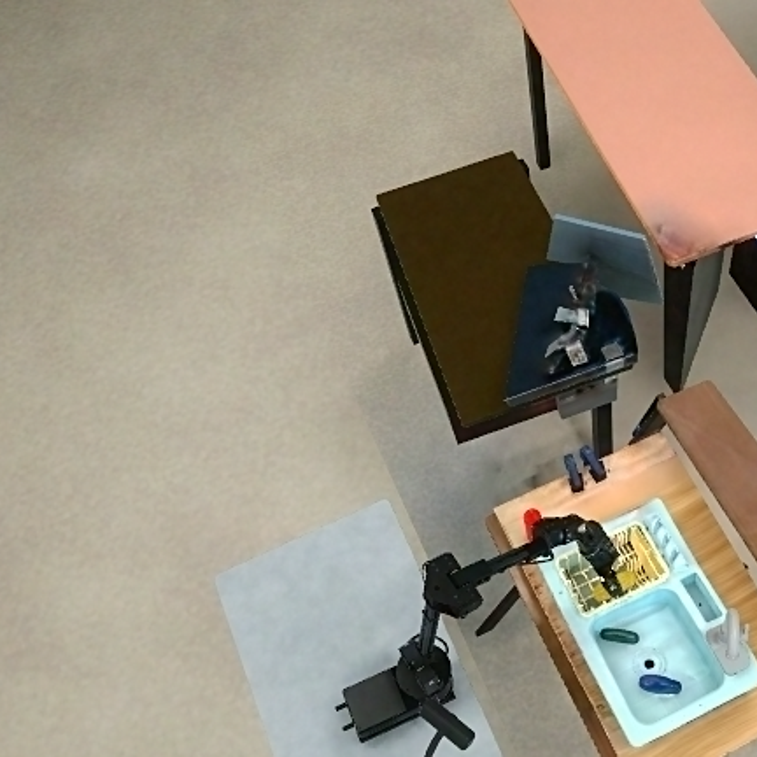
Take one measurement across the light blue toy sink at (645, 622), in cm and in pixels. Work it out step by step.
Actual size ≈ 26.7 cm
Edge pixels: (582, 655), (712, 588)
Apparent size = √((712 − 582)² + (655 − 588)²) = 146 px
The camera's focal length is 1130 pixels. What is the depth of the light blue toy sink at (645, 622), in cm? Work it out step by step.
Distance from the camera = focal length × actual size / apparent size = 1130 × 26.7 / 146 = 206.7 cm
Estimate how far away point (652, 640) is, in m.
2.078
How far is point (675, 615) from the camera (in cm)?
209.4
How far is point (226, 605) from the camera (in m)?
2.225
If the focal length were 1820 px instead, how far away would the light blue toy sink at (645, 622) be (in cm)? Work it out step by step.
Distance from the camera = focal length × actual size / apparent size = 1820 × 26.7 / 146 = 332.8 cm
